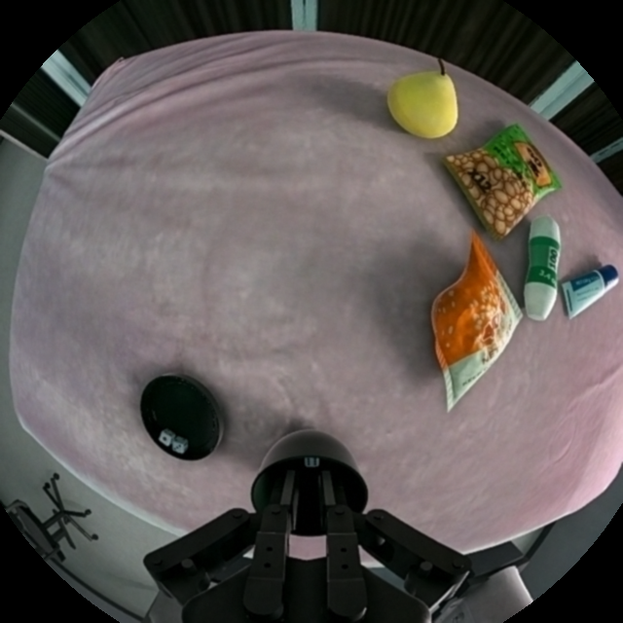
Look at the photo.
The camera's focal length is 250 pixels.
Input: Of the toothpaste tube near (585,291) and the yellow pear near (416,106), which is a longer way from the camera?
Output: The toothpaste tube is more distant.
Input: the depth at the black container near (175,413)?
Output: About 0.194 m.
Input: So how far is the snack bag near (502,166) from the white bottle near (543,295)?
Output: Close to 0.139 m.
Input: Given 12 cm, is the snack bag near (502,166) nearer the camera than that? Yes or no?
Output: No.
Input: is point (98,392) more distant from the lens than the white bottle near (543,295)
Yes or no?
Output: Yes.
